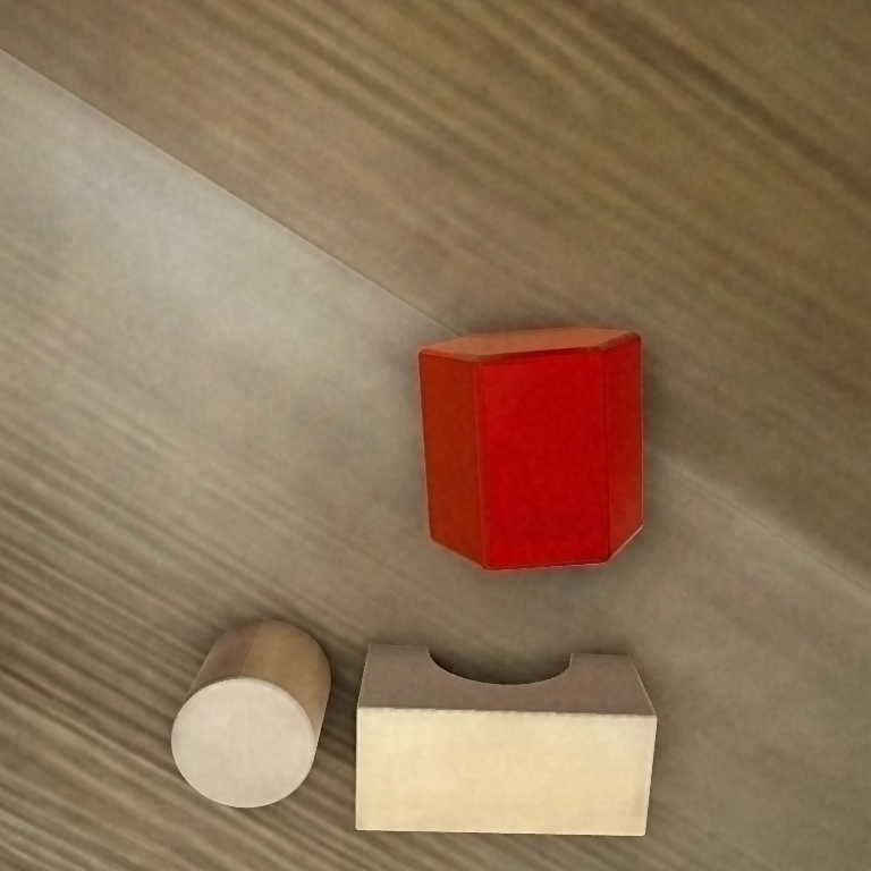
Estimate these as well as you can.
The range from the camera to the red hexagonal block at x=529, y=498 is 6.5 inches.
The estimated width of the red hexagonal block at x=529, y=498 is 1.6 inches.
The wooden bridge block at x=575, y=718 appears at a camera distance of 7.3 inches.
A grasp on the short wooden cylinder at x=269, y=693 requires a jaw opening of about 1.1 inches.
